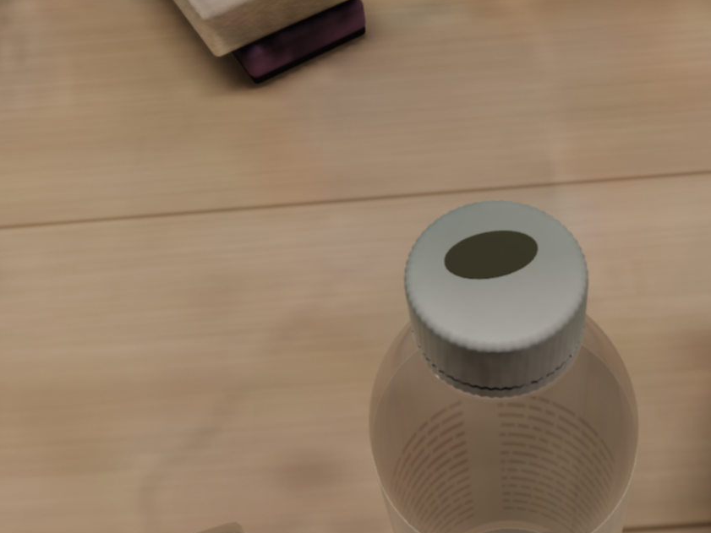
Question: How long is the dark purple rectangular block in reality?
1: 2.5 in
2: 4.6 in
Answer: 1

